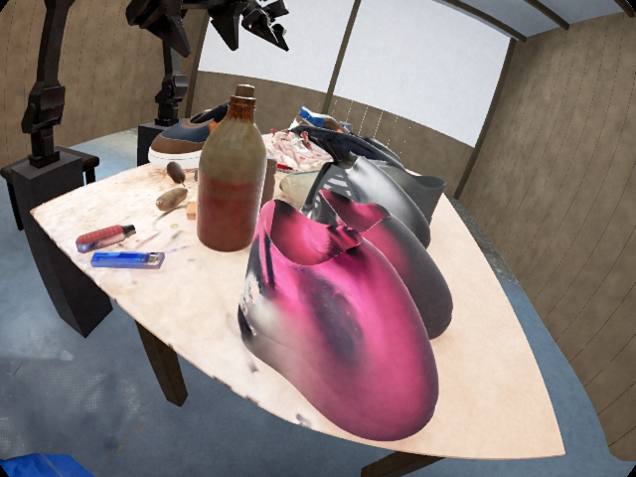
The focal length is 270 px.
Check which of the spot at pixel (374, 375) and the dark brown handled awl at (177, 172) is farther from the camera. That would be the dark brown handled awl at (177, 172).
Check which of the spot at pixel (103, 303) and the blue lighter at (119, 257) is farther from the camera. That would be the spot at pixel (103, 303).
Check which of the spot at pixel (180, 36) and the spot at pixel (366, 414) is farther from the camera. That would be the spot at pixel (180, 36).
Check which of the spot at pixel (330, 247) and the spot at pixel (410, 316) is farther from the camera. That would be the spot at pixel (330, 247).
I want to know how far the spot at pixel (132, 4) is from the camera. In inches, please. Somewhere near 6.4 inches.
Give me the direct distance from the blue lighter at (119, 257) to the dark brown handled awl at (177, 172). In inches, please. Estimated: 8.4 inches.
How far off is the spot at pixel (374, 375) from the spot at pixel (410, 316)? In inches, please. Approximately 1.7 inches.
